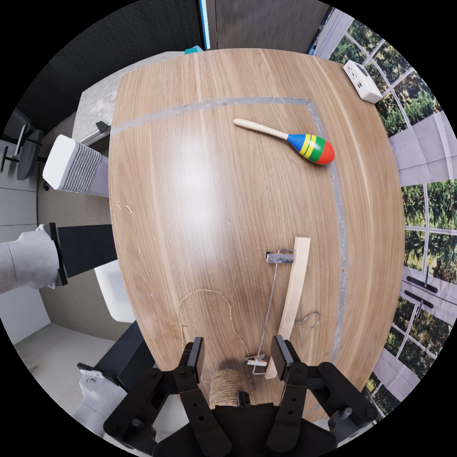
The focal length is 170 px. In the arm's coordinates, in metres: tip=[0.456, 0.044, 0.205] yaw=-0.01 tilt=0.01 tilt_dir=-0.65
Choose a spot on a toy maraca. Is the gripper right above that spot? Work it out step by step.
Toy maraca: pixel (315, 150)
Spot straight below the gripper: (232, 279)
Offset right in the picture ≈ 0.140 m
Offset up in the picture ≈ 0.226 m
Picture right, in the arm's axes = (cos(yaw), sin(yaw)) = (cos(-0.01), sin(-0.01)) = (1.000, -0.010)
Picture up, in the arm's axes = (-sin(yaw), cos(yaw)) = (0.010, 1.000)
Move = offset right × picture right + offset up × picture up = 0.140 × (1.000, -0.010) + 0.226 × (0.010, 1.000) = (0.142, 0.225) m
New position = tip + move = (0.456, 0.044) + (0.142, 0.225) = (0.598, 0.269) m
Distance to move = √(0.142² + 0.225²) = 0.266 m
Lined up (within 0.02 m)? 0.266 ≥ 0.02, so no
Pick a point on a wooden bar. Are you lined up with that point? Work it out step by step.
Wooden bar: pixel (301, 260)
Spot straight below the gripper: (232, 279)
Offset right in the picture ≈ 0.120 m
Offset up in the picture ≈ 0.038 m
Picture right, in the arm's axes = (cos(yaw), sin(yaw)) = (cos(-0.01), sin(-0.01)) = (1.000, -0.010)
Picture up, in the arm's axes = (-sin(yaw), cos(yaw)) = (0.010, 1.000)
Move = offset right × picture right + offset up × picture up = 0.120 × (1.000, -0.010) + 0.038 × (0.010, 1.000) = (0.120, 0.037) m
New position = tip + move = (0.456, 0.044) + (0.120, 0.037) = (0.576, 0.081) m
Distance to move = √(0.120² + 0.037²) = 0.126 m
Lined up (within 0.02 m)? 0.126 ≥ 0.02, so no
